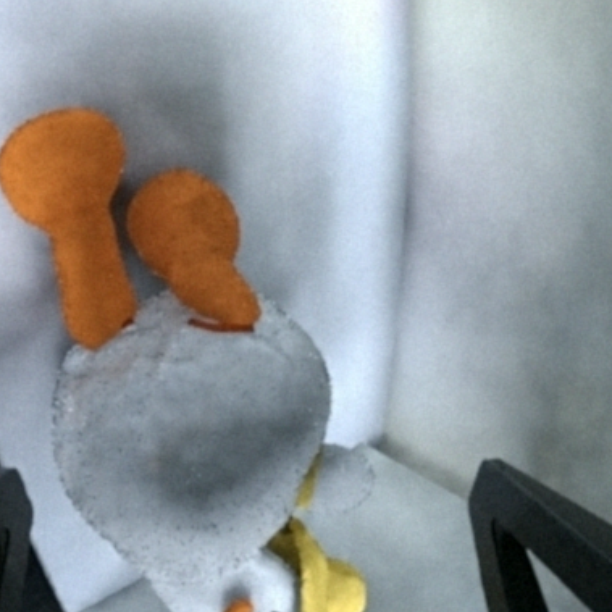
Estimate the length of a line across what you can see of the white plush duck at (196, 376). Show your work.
Real size ~ 6.8 cm
Endpoints: (50, 441), (303, 330)
Size in pixels = sqrt((303 - 50)**2 + (441 - 330)**2) = 276 px
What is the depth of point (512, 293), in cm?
21.0
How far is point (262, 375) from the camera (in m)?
0.114
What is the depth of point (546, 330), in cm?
20.2
